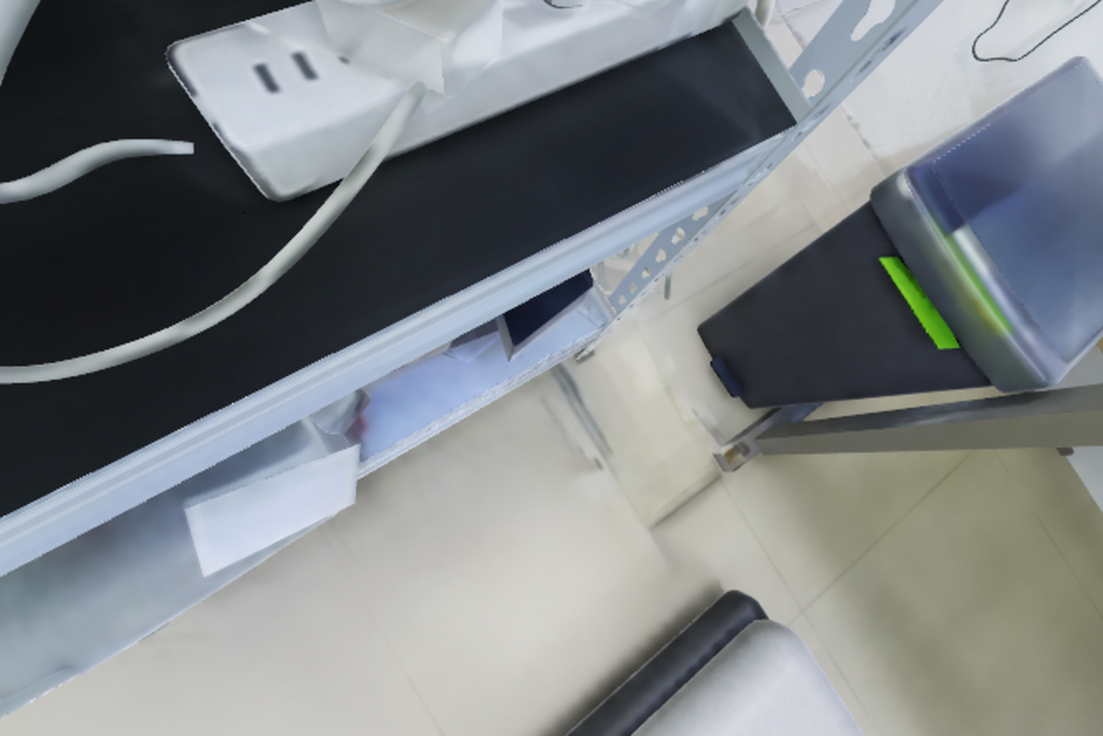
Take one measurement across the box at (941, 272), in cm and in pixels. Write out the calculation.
Real size ≈ 23.3 cm
Endpoints: (879, 183), (1024, 390)
Size in the image = sqrt((1024 - 879)^2 + (390 - 183)^2) = 253 px
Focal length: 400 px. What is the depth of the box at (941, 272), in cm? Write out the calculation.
Depth = focal length * real size / size in the image = 400 * 23.3 / 253 = 36.8 cm
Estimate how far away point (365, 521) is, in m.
0.597
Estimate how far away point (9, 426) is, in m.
0.140
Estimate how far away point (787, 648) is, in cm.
49.5
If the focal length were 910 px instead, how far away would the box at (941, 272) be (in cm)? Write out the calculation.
Depth = focal length * real size / size in the image = 910 * 23.3 / 253 = 83.8 cm
